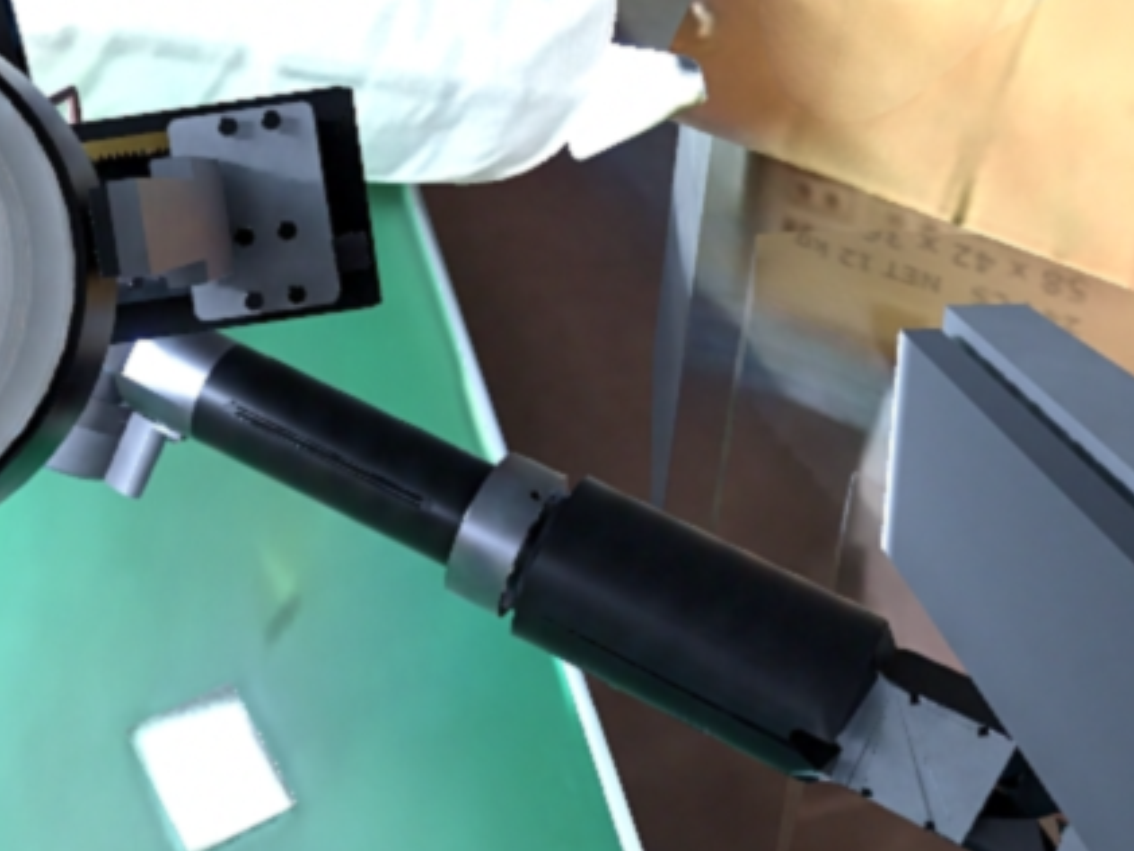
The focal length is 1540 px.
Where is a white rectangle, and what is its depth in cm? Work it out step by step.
Location: (219, 779)
Endpoints: (159, 793), (260, 740)
Apparent span = sqrt((260 - 159)^2 + (793 - 740)^2) = 114 px
Actual span: about 5.1 cm
Depth = focal length * actual span / apparent span = 1540 * 5.1 / 114 = 68.9 cm
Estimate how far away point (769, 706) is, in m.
0.420
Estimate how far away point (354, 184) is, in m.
0.300
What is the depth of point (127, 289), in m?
0.298
